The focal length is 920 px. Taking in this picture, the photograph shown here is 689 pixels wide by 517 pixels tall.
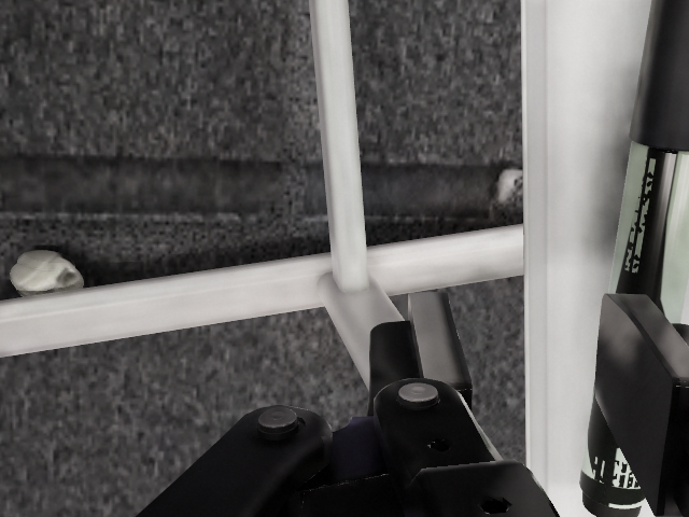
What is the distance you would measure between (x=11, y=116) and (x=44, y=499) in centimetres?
44.1

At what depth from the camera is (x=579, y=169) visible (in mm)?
213

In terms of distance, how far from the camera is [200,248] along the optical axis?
1002 mm

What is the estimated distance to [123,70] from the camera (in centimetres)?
92.6

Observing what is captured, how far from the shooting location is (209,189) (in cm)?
98.3

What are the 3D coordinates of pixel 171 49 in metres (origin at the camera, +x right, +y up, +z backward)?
(-0.175, 0.212, -0.929)

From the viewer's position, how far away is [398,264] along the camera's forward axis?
0.946m

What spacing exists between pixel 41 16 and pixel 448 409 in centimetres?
87.5

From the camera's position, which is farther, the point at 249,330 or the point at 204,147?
the point at 249,330

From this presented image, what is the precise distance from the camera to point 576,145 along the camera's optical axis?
21.1cm

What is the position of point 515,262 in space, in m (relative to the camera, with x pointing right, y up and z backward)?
(0.182, -0.004, -0.973)

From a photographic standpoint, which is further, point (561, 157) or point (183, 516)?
point (561, 157)

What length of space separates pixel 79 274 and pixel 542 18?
0.811 meters

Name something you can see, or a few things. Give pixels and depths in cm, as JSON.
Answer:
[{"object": "marker", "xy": [671, 198], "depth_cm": 20.1}]

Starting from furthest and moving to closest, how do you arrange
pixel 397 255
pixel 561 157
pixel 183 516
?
pixel 397 255, pixel 561 157, pixel 183 516

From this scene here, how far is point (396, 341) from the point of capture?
0.492 ft

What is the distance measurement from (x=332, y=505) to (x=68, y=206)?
0.896 meters

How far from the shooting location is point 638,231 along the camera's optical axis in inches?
8.10
